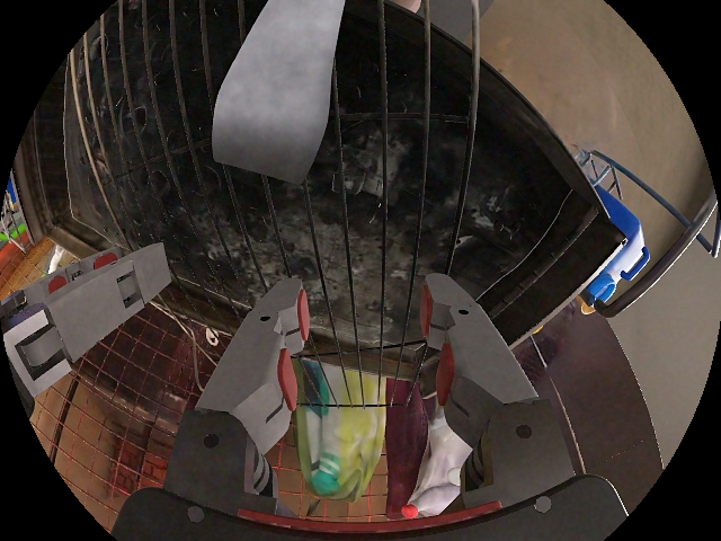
**Which is farther out, the point at <270, 345> or the point at <239, 197>? Answer in a sentence.**
When the point at <270, 345> and the point at <239, 197> are compared by camera distance, the farther is the point at <239, 197>.

**What is the direct line distance between the metal scraper located at <292, 106> and the wire grill grate located at <474, 60>? Answer in a sentence.**
Taking depth into account, the metal scraper located at <292, 106> and the wire grill grate located at <474, 60> are 10.7 cm apart.

**What is the distance between the camera and the metal scraper located at <292, 106>? Answer in a sentence.**
The metal scraper located at <292, 106> lies at roughly 11.7 cm from the camera.

**Tell me: the wire grill grate located at <474, 60> or the point at <345, 513>, which is nearer the camera? Answer in a sentence.**
The nearer to the camera, of the wire grill grate located at <474, 60> and the point at <345, 513>, is the wire grill grate located at <474, 60>.

**what is the distance from camera to the point at <596, 123> minus the distance to the point at <473, 95>
Answer in a sentence.**
Seen from the camera, the point at <596, 123> lies further off than the point at <473, 95> by about 56.7 cm.

